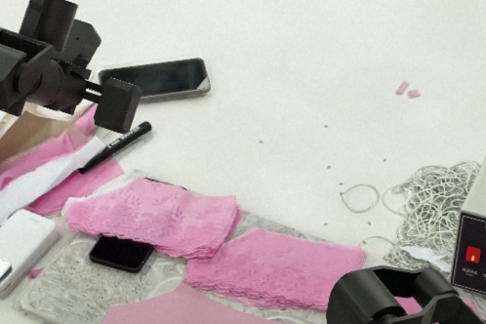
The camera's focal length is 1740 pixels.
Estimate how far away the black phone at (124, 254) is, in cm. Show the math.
Real size ≈ 7.9 cm
Edges: (93, 246), (147, 260)
Apparent size = √((147 - 93)² + (260 - 246)²) = 56 px
Depth = focal length · real size / apparent size = 1740 · 7.9 / 56 = 245.5 cm
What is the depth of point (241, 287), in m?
2.31
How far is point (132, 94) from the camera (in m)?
2.12
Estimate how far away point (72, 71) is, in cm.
212.1
